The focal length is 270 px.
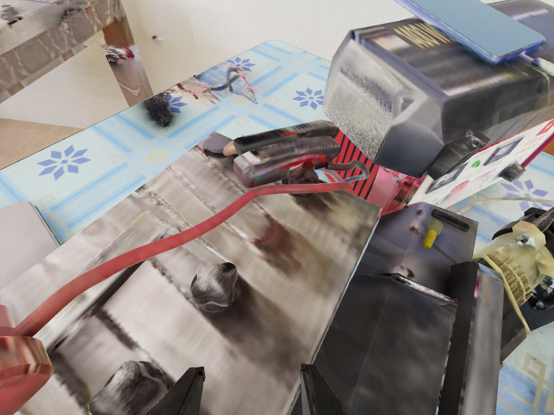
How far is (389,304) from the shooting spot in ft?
0.59

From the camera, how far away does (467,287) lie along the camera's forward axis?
6.12 inches

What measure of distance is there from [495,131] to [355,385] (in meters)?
0.26

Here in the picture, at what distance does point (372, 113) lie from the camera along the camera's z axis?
0.25 m

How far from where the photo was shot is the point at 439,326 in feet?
0.57

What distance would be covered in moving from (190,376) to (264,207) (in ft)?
0.32

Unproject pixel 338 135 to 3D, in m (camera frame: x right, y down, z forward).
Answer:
(0.086, -0.101, 0.372)

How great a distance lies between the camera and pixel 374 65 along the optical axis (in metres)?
0.24

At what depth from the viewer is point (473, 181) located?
382 mm

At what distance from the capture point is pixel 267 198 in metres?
0.17

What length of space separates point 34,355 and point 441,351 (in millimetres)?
198

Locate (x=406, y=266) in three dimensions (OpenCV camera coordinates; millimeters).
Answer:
(92, 42, 189)

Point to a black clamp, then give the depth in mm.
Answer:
(271, 149), 151 mm

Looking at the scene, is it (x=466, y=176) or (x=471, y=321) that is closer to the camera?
(x=471, y=321)

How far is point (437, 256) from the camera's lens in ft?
0.64

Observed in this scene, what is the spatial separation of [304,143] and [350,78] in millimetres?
142

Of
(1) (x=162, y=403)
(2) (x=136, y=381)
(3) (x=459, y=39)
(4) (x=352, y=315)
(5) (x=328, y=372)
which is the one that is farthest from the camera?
(3) (x=459, y=39)

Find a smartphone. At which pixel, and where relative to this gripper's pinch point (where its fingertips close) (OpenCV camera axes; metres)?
(482,34), offset (0.210, -0.225, 0.175)

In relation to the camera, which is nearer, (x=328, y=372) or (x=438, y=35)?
(x=328, y=372)
